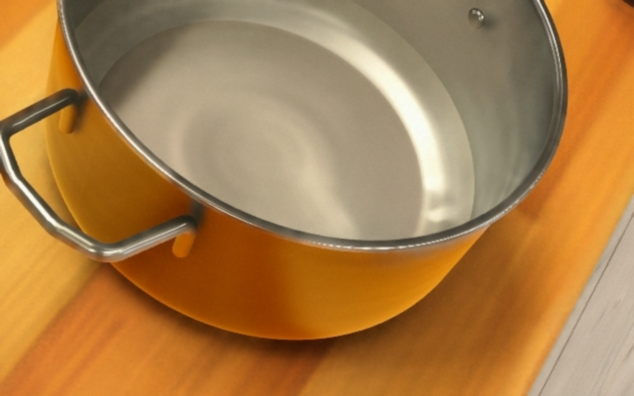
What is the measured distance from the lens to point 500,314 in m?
0.379

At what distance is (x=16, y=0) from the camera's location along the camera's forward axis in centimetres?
38.7

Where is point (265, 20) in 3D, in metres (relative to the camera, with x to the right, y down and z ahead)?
(-0.015, -0.053, 0.409)

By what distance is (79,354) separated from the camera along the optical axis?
334 millimetres

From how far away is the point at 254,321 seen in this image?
33.3 cm

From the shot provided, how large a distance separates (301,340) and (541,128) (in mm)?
82

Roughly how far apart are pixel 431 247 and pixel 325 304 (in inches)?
1.21

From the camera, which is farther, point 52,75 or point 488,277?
point 488,277

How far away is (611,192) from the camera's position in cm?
41.6

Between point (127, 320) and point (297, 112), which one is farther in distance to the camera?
point (297, 112)

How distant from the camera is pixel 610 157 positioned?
424 mm

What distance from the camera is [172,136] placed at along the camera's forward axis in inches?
14.79

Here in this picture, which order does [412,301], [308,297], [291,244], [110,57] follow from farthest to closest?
[110,57] → [412,301] → [308,297] → [291,244]

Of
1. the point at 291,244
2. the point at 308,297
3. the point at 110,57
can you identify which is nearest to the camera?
the point at 291,244

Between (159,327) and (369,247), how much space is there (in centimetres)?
7.1

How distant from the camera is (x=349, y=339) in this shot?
36.0 centimetres

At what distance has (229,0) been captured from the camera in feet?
1.334

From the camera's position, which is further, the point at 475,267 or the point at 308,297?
the point at 475,267

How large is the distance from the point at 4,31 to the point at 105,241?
0.081m

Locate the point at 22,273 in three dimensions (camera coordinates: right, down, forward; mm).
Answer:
(-74, 19, 341)

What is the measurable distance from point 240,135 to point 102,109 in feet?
0.289

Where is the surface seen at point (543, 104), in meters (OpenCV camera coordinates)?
(0.058, -0.024, 0.351)

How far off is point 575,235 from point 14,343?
167mm
